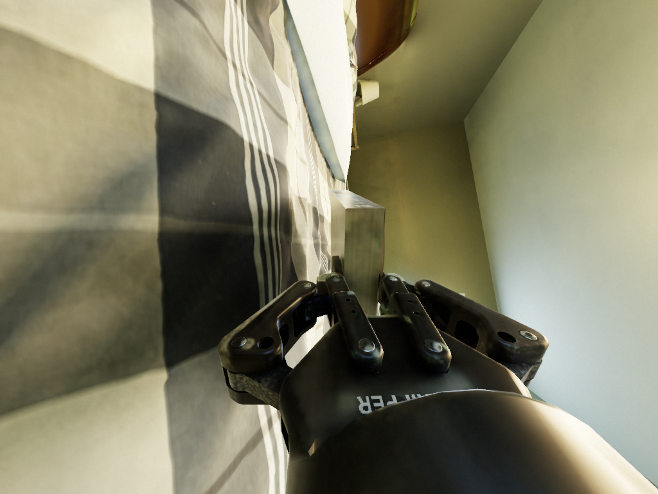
Let me check the distance from point (12, 216) to the white pillow at (319, 28). A rough figure will do. 48 centimetres
How much distance separates the camera from the white pillow at (319, 28)? A rough figure will do. 35 centimetres
Compute the depth of point (351, 434) in camera coordinates. A rough figure will do. 4 centimetres
Which object, point (563, 482) or point (458, 377), has more distance to the camera? point (458, 377)
Depth to point (69, 425), please. A rough figure will do. 8 centimetres
From the camera's point of view, which is nearer: point (12, 216) or point (630, 485)? point (630, 485)
Please report the distance between the lens and point (204, 176). A rough figure will do. 13 centimetres
